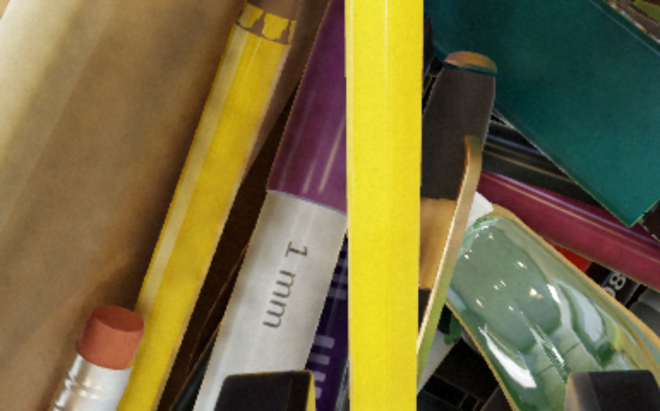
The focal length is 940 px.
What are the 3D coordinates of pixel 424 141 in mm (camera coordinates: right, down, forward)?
(12, -8, 118)

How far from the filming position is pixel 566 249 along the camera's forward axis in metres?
0.13

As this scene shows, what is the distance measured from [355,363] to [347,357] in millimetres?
38

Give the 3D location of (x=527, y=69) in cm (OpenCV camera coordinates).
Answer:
(2.6, -1.8, 12.3)

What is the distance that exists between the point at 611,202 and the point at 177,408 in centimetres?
6.9

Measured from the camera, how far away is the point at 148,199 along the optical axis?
126 millimetres

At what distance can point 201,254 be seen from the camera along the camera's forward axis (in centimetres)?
12.1

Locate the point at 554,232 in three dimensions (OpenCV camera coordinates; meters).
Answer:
(0.032, 0.004, 0.129)

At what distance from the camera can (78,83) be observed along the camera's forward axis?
0.262 ft

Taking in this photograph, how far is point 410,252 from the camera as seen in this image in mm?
91

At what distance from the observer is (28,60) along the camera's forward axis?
2.82 inches

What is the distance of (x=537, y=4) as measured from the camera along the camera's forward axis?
12.2cm

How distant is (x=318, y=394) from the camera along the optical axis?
0.13 m

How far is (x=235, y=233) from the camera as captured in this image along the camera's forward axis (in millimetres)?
172
